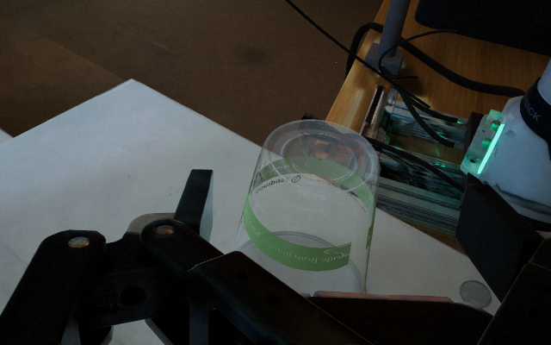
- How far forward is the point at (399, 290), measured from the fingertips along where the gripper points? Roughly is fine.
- 3 in.
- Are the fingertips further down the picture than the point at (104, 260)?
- No.
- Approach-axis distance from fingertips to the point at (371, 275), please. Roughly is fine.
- 4 in.
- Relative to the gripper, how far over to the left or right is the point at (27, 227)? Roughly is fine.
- Left 7 in.
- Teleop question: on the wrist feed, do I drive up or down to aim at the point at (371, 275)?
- Down.
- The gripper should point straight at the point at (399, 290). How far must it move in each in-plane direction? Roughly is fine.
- Right 2 in, down 4 in.
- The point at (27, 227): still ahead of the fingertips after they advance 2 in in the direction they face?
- Yes.
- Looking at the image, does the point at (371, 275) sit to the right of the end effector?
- Yes.
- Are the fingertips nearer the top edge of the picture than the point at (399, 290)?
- Yes.
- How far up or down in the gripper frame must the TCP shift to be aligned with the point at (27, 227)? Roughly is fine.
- Down 3 in.
